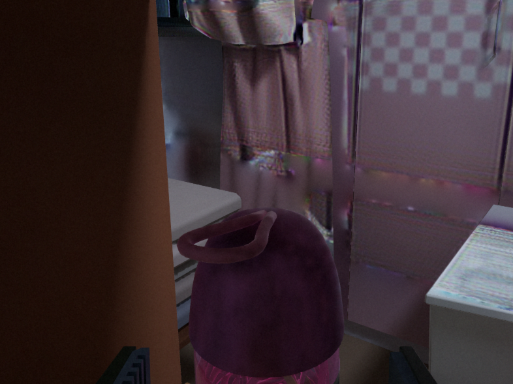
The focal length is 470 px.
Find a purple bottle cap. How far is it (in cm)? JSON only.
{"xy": [267, 299], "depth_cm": 9.5}
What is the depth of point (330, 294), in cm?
10.2
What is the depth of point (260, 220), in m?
0.105
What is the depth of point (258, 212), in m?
0.105
